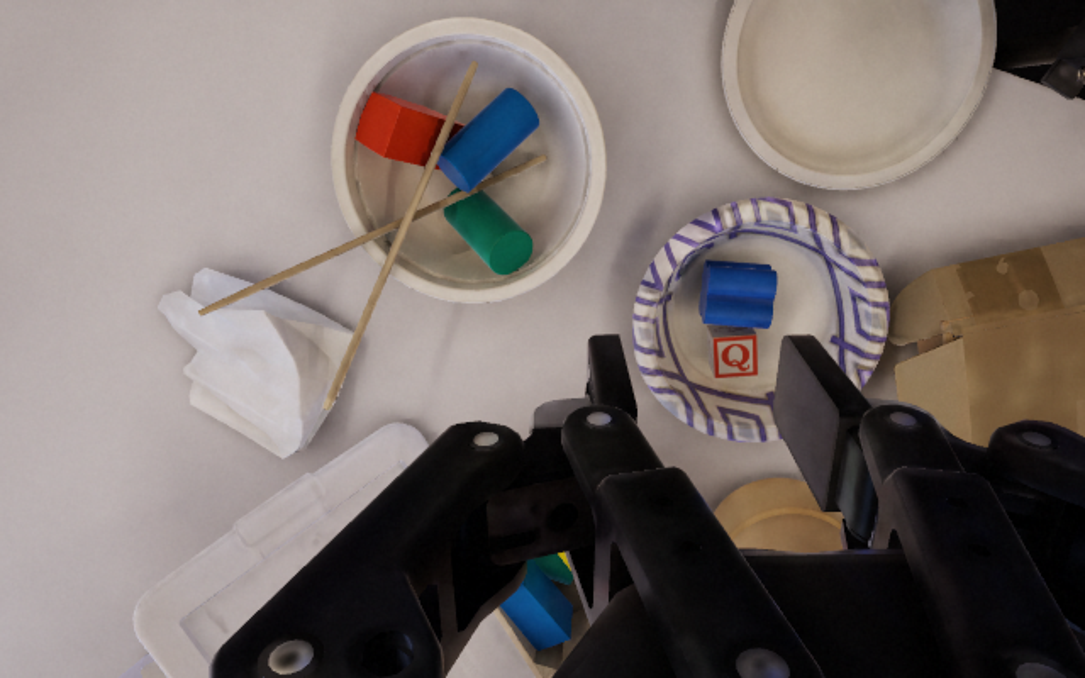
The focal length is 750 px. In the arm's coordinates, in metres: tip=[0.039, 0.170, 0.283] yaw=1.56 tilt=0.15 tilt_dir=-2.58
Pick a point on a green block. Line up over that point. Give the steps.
Green block: at (514, 250)
Going straight down, the gripper lands at: (641, 208)
Error right in the picture ≈ -0.074 m
Error up in the picture ≈ -0.018 m
Picture right, in the arm's axes = (cos(yaw), sin(yaw)) = (cos(1.56), sin(1.56)) = (0.011, 1.000)
Picture up, in the arm's axes = (-sin(yaw), cos(yaw)) = (-1.000, 0.011)
Move = error right × picture right + error up × picture up = -0.074 × (0.011, 1.000) + (-0.018) × (-1.000, 0.011) = (0.017, -0.074) m
New position = tip + move = (0.039, 0.170) + (0.017, -0.074) = (0.056, 0.096) m
Length of the move = √(0.017² + (-0.074)²) = 0.076 m
Already lined up (within 0.02 m)? 0.076 ≥ 0.02, so no
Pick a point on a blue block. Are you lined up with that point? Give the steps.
Blue block: at (740, 299)
Going straight down, the gripper lands at: (641, 208)
Error right in the picture ≈ 0.059 m
Error up in the picture ≈ -0.049 m
Picture right, in the arm's axes = (cos(yaw), sin(yaw)) = (cos(1.56), sin(1.56)) = (0.011, 1.000)
Picture up, in the arm's axes = (-sin(yaw), cos(yaw)) = (-1.000, 0.011)
Move = error right × picture right + error up × picture up = 0.059 × (0.011, 1.000) + (-0.049) × (-1.000, 0.011) = (0.050, 0.058) m
New position = tip + move = (0.039, 0.170) + (0.050, 0.058) = (0.089, 0.228) m
Length of the move = √(0.050² + 0.058²) = 0.077 m
Lined up (within 0.02 m)? 0.077 ≥ 0.02, so no
